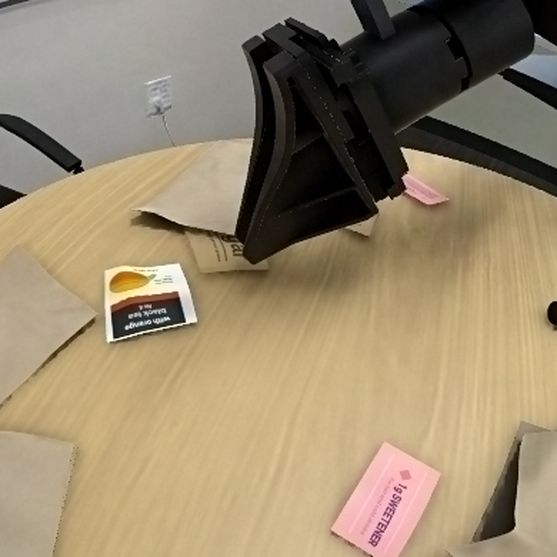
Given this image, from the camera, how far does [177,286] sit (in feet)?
0.934

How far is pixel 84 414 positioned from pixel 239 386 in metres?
0.087

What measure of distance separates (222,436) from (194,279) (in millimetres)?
119

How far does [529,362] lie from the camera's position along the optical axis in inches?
10.15

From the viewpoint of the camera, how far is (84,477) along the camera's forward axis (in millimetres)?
187

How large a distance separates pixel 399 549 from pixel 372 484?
35 mm

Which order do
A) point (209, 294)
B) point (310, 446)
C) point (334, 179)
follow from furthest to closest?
point (209, 294)
point (334, 179)
point (310, 446)

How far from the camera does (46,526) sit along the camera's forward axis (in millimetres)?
164

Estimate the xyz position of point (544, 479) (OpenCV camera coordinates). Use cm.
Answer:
(12.8, 9.8, 17.1)

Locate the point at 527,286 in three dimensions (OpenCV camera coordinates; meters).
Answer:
(0.201, 0.004, 0.318)

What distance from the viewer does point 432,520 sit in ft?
0.590

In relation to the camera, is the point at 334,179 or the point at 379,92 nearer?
the point at 379,92

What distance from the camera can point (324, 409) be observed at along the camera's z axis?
0.745ft

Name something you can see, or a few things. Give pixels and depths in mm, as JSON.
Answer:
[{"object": "tea bag packet", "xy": [152, 297], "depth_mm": 272}, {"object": "pink sweetener packet", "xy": [377, 524], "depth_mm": 176}]

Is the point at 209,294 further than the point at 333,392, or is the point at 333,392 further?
the point at 209,294

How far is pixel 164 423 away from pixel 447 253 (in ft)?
0.827

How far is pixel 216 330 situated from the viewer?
0.264 metres

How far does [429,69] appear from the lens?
7.44 inches
